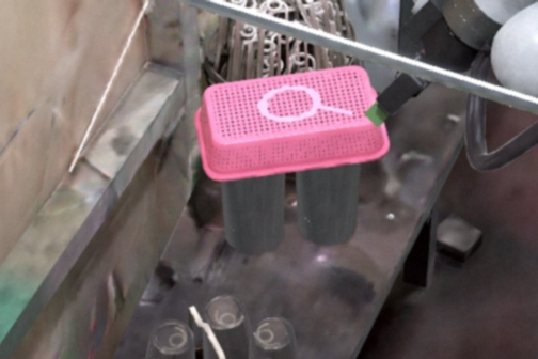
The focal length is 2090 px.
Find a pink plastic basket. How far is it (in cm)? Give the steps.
Position in the image: (209, 120)
Edge pixels: (284, 74), (297, 170)
Span in pixels = sqrt((297 - 284)^2 + (170 - 74)^2) = 97 px
Actual span: about 13.1 cm
Distance = focal length * actual span / span in pixels = 2090 * 13.1 / 97 = 282.3 cm
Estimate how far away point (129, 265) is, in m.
3.024
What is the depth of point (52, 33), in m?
2.512
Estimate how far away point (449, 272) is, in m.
3.397
